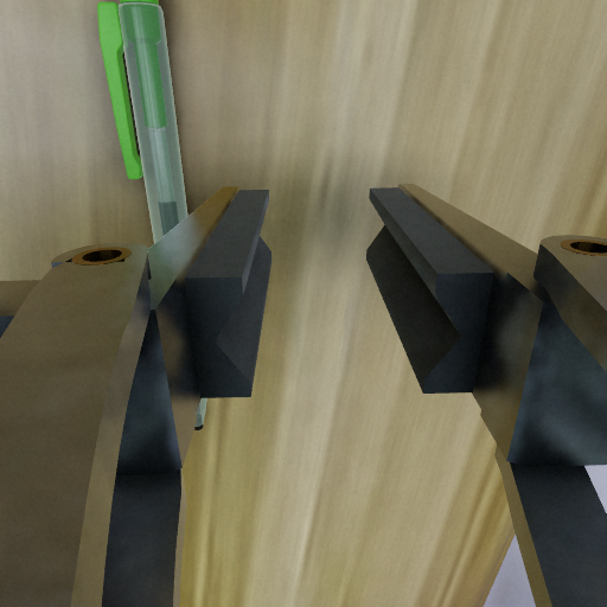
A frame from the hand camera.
Of pixel x=345, y=356 and the green ballpoint pen at x=145, y=74, the one nearer the lens is the green ballpoint pen at x=145, y=74.
Seen from the camera, pixel x=319, y=285 lies at a depth of 16.2 centimeters.
Between pixel x=285, y=295 and pixel x=186, y=556, the one lying at greater depth is pixel x=186, y=556.
